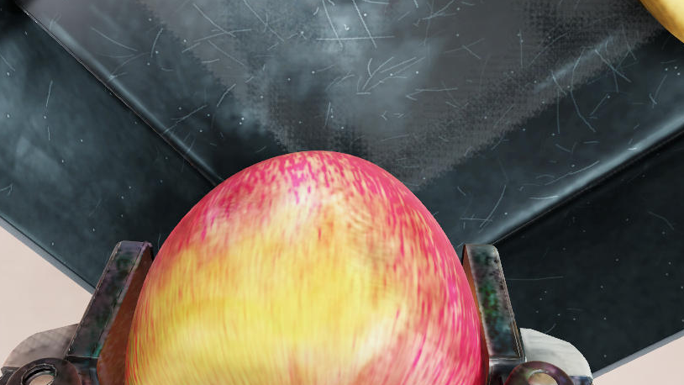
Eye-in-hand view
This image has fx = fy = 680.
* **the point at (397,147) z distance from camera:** 302 mm
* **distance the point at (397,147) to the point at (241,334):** 200 mm
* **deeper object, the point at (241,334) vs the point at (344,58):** The point at (344,58)
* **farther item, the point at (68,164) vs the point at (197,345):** The point at (68,164)
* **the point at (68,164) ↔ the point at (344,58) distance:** 115 mm
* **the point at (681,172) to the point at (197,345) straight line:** 235 mm
